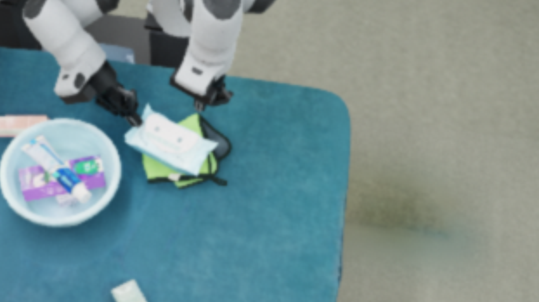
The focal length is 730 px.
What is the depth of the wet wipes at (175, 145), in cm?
163.5
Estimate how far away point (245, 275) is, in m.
1.552
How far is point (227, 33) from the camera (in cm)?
128.5
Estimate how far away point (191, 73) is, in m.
1.370
